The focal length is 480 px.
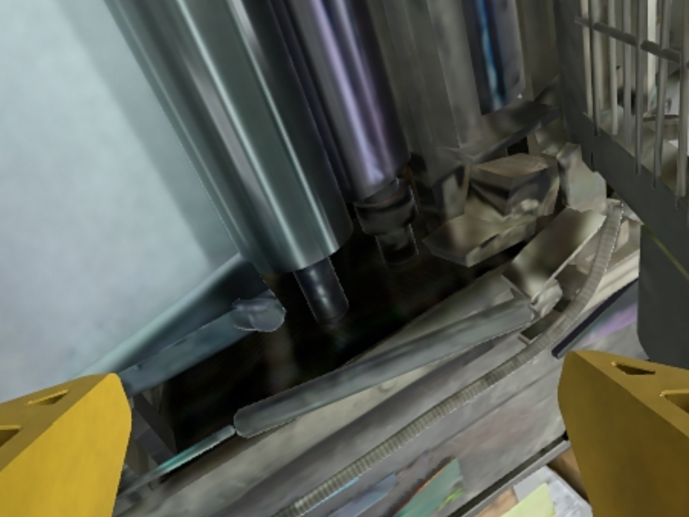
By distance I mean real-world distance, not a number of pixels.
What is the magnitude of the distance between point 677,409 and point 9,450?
0.305 ft

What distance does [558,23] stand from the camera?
0.28 metres

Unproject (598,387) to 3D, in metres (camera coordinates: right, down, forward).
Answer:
(0.044, 0.022, 0.085)

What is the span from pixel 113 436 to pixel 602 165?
274 millimetres

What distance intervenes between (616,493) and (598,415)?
0.48 inches

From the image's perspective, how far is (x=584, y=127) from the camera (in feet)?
0.93

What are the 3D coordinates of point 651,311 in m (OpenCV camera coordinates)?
(0.159, 0.026, 0.249)

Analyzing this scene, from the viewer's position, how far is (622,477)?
3.08 inches

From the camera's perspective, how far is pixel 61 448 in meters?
0.07

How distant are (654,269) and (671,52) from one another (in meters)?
0.11

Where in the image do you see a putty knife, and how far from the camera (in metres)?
[426, 499], 0.431 metres

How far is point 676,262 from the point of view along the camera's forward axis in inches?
8.33

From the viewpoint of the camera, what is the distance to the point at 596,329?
42.1cm

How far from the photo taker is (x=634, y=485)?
0.246 ft

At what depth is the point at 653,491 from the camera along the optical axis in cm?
7.0
